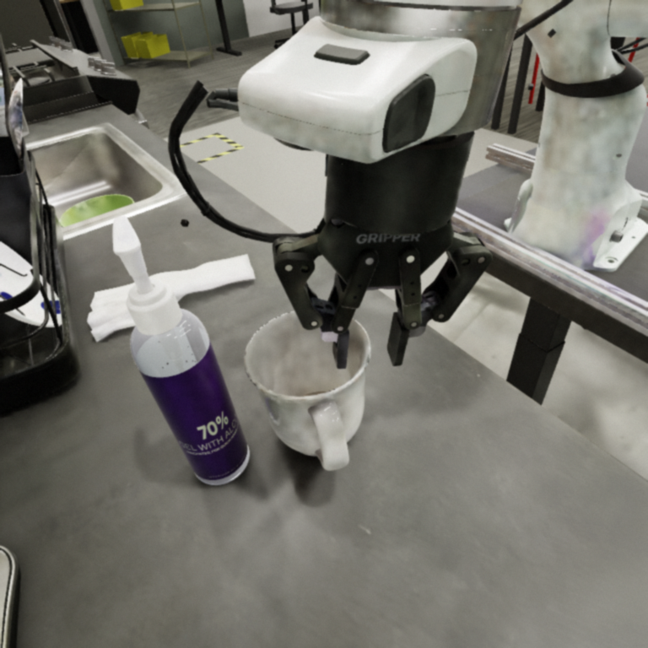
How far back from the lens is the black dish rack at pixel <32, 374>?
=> 16 in
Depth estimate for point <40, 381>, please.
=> 17 in
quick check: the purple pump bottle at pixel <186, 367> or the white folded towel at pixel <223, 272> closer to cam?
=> the purple pump bottle
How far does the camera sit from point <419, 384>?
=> 16 in
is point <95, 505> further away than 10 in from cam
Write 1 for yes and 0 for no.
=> 1
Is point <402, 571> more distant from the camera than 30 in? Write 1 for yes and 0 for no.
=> 0
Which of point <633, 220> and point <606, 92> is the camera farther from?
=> point <633, 220>
